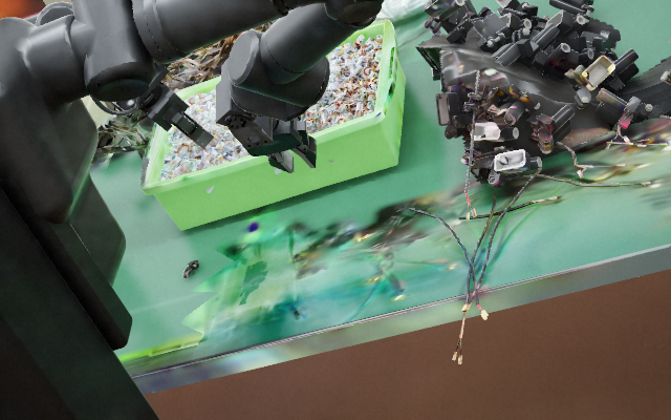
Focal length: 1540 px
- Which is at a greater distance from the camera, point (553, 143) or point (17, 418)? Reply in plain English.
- Farther: point (553, 143)
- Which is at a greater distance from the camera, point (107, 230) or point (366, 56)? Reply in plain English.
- Farther: point (366, 56)
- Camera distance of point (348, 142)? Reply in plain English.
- Approximately 237 centimetres.
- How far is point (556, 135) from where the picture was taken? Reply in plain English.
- About 220 centimetres from the camera.
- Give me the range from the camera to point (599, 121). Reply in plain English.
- That's 225 centimetres.
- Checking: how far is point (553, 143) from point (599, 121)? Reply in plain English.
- That's roughly 9 centimetres.
